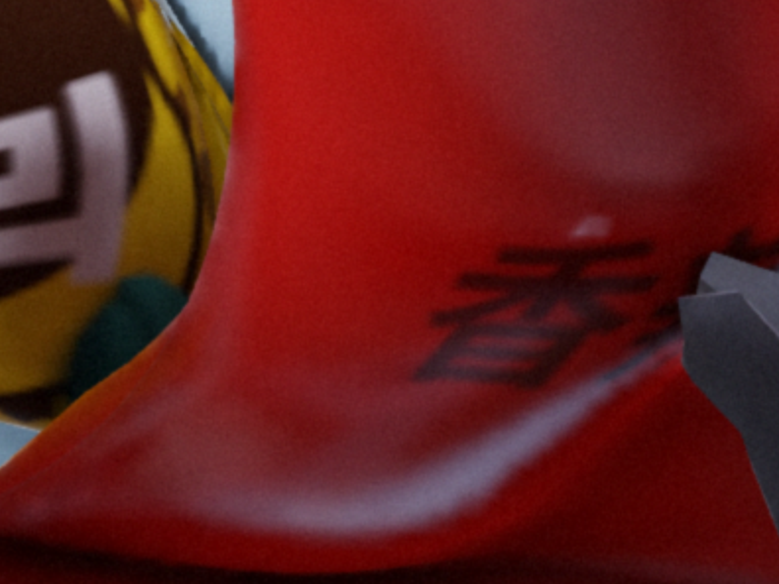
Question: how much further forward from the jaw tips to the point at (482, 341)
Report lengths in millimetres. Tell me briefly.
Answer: 6 millimeters ahead.

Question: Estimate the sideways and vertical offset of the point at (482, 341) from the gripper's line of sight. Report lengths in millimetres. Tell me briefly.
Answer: The offset is 12 millimeters right and 5 millimeters down.

